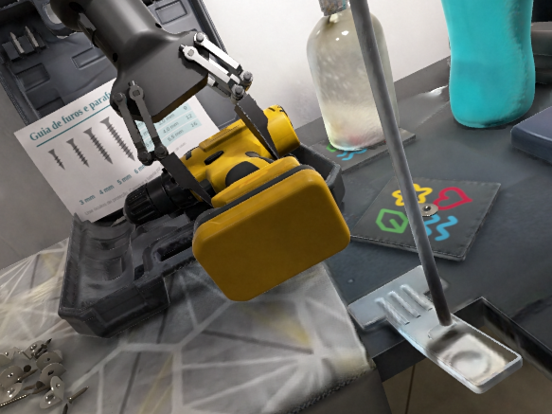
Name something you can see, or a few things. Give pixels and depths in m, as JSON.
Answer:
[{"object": "turquoise water bottle", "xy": [483, 25], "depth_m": 0.335}, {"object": "desk lamp", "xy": [398, 303], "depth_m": 0.244}]

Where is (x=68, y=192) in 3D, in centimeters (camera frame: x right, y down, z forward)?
(-24.0, -1.6, 45.5)

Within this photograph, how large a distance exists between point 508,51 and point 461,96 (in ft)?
0.163

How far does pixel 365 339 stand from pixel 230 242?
9.8 cm

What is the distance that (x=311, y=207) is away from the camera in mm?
235

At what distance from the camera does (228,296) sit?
25.4cm

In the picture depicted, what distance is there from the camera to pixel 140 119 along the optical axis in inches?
12.65

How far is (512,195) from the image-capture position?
0.979ft

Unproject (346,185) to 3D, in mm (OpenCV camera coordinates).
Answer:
(66, -21, 386)

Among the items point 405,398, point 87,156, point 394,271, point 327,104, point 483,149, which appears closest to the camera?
point 394,271

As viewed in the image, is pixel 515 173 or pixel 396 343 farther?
pixel 515 173

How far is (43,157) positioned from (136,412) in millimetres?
334

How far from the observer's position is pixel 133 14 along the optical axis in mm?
295

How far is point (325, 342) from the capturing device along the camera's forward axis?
9.59 inches

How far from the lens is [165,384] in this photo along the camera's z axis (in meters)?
0.256

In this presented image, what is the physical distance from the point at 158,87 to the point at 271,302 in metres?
0.184

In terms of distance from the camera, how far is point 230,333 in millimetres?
274

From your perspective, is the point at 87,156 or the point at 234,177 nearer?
the point at 234,177
